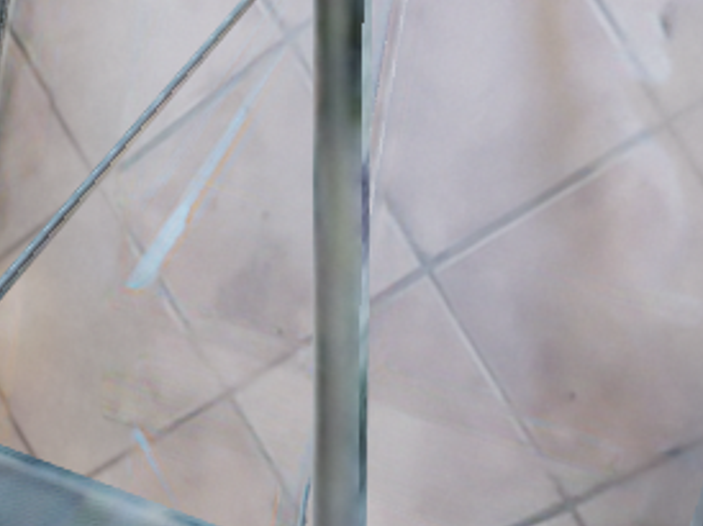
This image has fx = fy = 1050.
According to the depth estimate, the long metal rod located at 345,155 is 146 mm from the camera.
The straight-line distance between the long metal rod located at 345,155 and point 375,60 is 1055 mm.
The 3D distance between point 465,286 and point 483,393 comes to 125 mm.
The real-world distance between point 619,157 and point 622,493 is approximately 367 mm.
